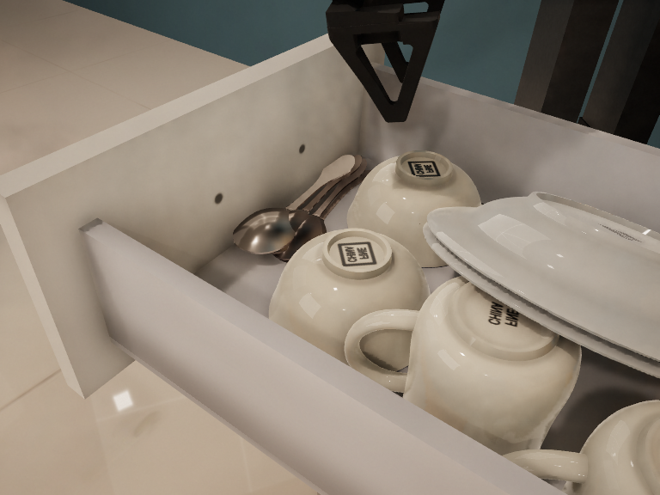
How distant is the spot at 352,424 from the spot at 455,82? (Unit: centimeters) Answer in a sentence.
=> From the spot at 455,82 to the spot at 352,424 it is 174.2 centimetres.
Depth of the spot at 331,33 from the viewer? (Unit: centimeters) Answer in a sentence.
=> In this image, the depth of the spot at 331,33 is roughly 35.0 centimetres.
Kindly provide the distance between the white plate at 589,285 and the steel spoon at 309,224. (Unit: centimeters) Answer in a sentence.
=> Taking depth into account, the white plate at 589,285 and the steel spoon at 309,224 are 23.6 centimetres apart.
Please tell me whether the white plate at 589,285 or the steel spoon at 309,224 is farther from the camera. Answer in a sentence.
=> Given the white plate at 589,285 and the steel spoon at 309,224, the farther one from the lens is the steel spoon.
